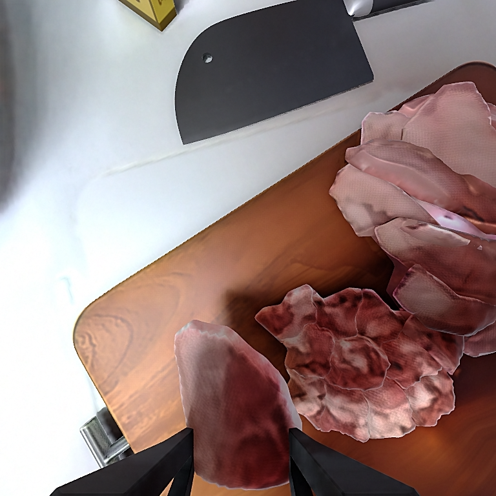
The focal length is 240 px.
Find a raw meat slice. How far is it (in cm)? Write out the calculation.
Location: (223, 370)
Endpoints: (184, 413), (289, 393)
Size in the image = sqrt((289 - 184)**2 + (413 - 393)**2) = 107 px
Physical size ~ 5.1 cm
Distance from the camera = focal length * physical size / size in the image = 240 * 5.1 / 107 = 11.4 cm
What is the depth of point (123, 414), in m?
0.17
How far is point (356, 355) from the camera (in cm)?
15.3
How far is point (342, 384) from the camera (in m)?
0.15
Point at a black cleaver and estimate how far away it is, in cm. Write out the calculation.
Location: (244, 50)
Endpoints: (279, 3), (312, 102)
Size in the image = sqrt((312 - 279)**2 + (102 - 3)**2) = 104 px
Physical size ~ 9.4 cm
Distance from the camera = focal length * physical size / size in the image = 240 * 9.4 / 104 = 21.7 cm
